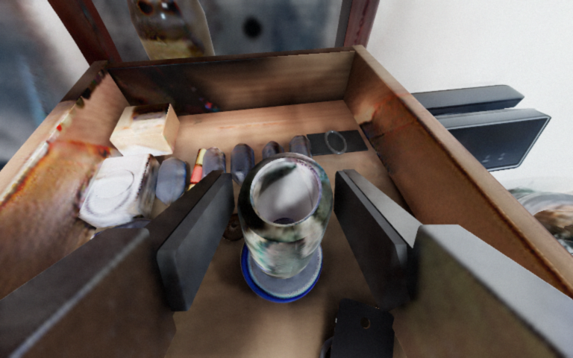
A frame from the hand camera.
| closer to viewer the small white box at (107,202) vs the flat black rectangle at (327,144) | the small white box |
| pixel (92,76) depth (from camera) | 0.155 m |
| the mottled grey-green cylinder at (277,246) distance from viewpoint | 0.059 m |
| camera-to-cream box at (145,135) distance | 0.159 m |
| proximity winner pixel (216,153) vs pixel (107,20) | pixel (216,153) |
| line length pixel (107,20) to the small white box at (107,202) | 0.283 m |
